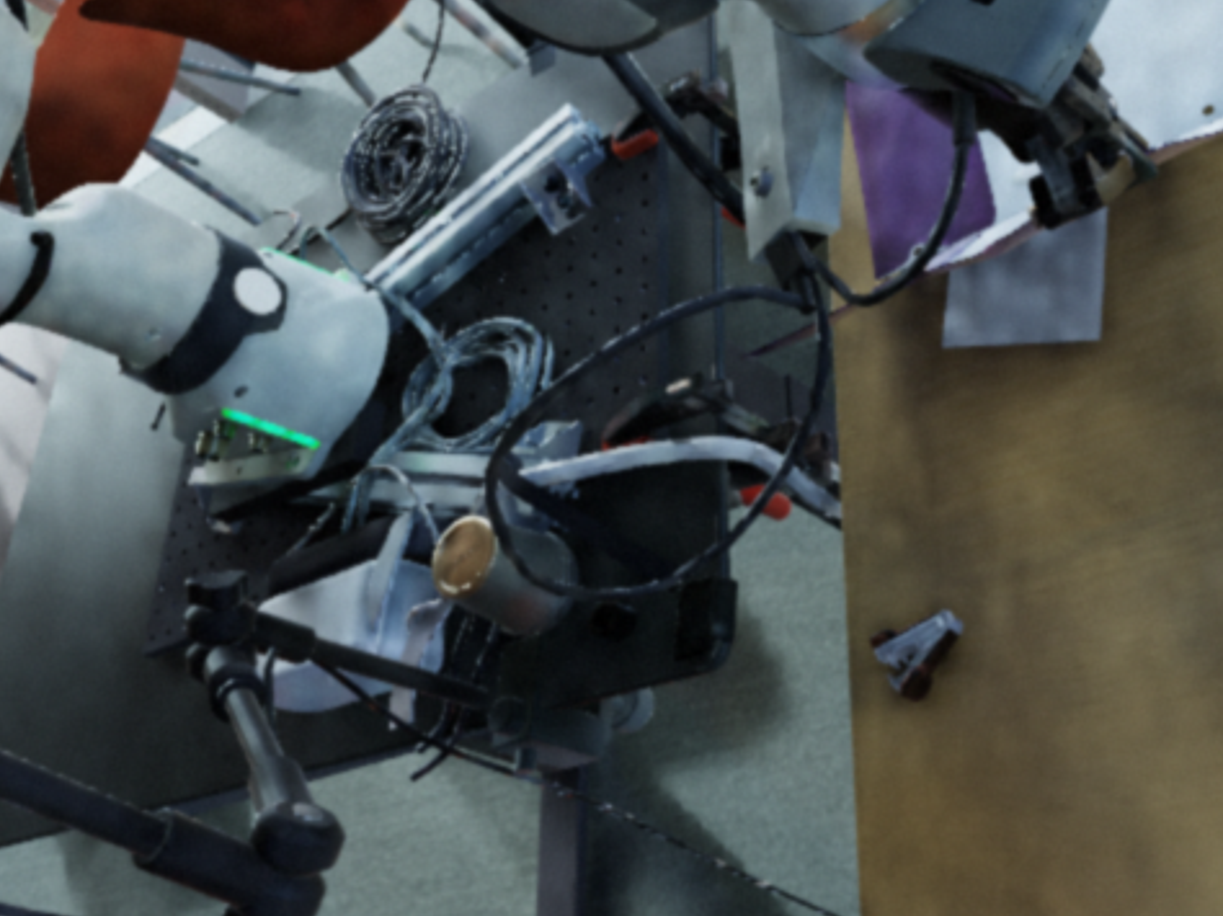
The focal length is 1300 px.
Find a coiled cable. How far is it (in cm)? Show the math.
Location: (362, 166)
Endpoints: (368, 231), (436, 95)
Size in pixels = √((436 − 368)² + (231 − 95)²) = 152 px
Actual size ≈ 14.5 cm
Distance = focal length × actual size ÷ size in pixels = 1300 × 14.5 ÷ 152 = 124.0 cm
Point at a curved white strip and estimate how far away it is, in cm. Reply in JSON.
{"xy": [643, 452], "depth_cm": 84.0}
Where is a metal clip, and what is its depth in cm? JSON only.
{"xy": [924, 636], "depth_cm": 77.2}
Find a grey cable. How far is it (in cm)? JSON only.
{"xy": [522, 383], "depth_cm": 95.5}
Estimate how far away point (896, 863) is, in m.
0.74
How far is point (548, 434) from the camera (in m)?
0.93
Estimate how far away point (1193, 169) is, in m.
0.81
